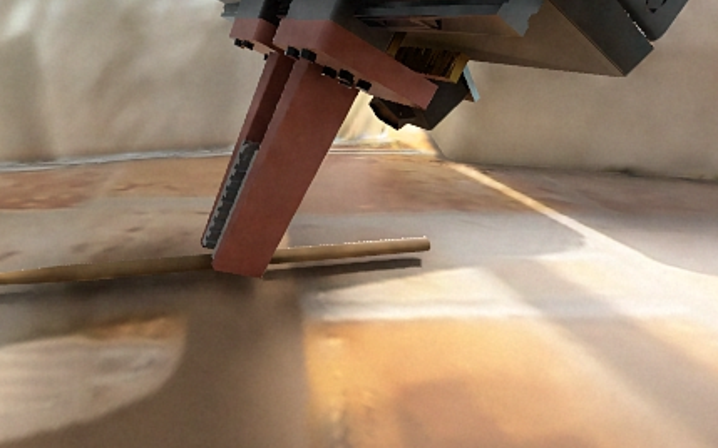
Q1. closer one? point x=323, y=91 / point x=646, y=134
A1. Point x=323, y=91.

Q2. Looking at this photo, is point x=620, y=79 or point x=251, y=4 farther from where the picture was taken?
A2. Point x=620, y=79.

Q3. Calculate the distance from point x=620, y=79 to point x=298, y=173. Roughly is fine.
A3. 23 centimeters.

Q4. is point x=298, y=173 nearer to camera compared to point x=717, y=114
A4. Yes.

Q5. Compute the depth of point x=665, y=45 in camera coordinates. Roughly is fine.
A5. 27 centimeters.

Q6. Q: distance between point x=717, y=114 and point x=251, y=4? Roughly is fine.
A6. 28 centimeters.

